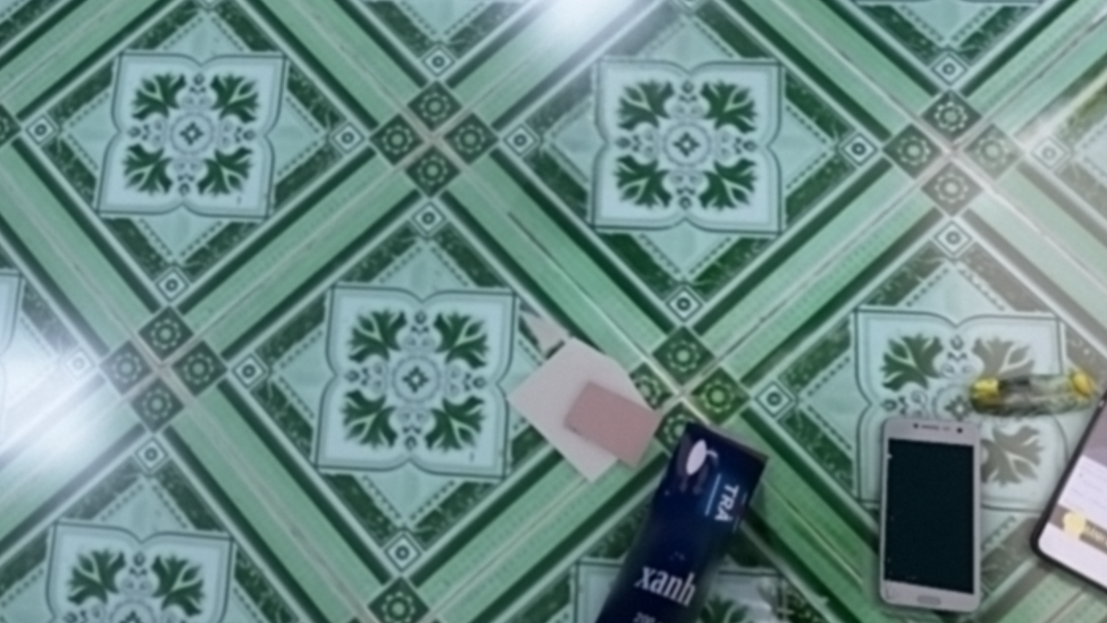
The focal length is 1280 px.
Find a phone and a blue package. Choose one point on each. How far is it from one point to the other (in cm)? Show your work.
Phone: at (938, 489), depth ≈ 100.4 cm
Blue package: at (668, 530), depth ≈ 96.4 cm
Difference across the image ≈ 22.1 cm
Depth difference = 100.4 − 96.4 = 4.0 cm
Total distance = √(difference across the image² + depth difference²) = √(22.1² + 4.0²) = 22.5 cm
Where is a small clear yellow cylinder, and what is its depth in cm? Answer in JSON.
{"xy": [993, 395], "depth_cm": 101.2}
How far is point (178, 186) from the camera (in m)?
1.167
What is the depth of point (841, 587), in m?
1.003
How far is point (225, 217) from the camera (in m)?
1.153
